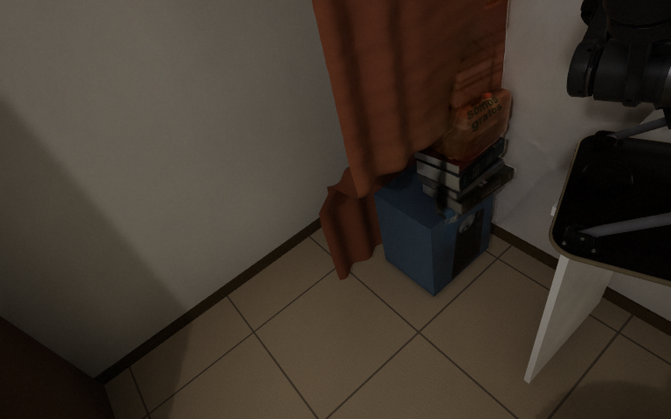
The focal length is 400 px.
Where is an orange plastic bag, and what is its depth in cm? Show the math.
Location: (471, 129)
Endpoints: (450, 157), (508, 90)
Apparent size = √((508 - 450)² + (157 - 90)²) = 89 px
Actual size ≈ 25.5 cm
Depth = focal length × actual size / apparent size = 400 × 25.5 / 89 = 114.6 cm
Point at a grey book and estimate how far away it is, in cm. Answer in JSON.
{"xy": [426, 181], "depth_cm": 134.7}
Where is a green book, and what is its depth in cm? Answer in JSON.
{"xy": [441, 176], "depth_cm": 128.3}
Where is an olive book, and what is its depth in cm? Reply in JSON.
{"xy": [469, 202], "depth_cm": 127.8}
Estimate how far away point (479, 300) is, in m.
1.484
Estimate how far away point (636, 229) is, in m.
0.587
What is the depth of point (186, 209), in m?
1.429
